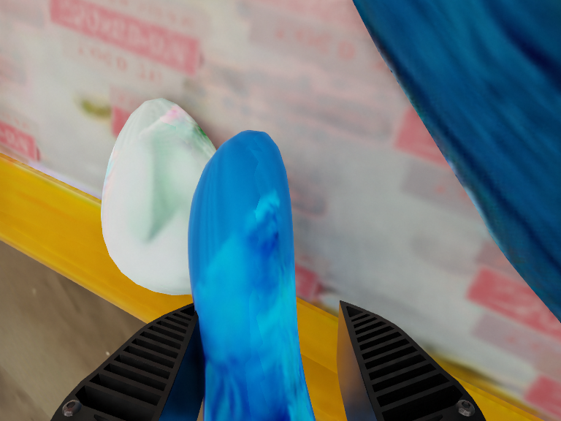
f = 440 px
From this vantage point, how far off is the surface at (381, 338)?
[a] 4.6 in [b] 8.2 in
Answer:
[a]
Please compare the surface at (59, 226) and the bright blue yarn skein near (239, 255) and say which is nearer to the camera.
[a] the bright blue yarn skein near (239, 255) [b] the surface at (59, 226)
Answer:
[a]
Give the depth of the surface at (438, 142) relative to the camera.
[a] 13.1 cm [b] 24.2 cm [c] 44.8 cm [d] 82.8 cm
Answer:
[a]
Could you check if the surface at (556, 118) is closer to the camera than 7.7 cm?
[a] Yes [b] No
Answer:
[b]
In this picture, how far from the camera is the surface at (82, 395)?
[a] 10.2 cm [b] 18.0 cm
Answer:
[a]
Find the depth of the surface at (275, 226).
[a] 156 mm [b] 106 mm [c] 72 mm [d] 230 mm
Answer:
[b]
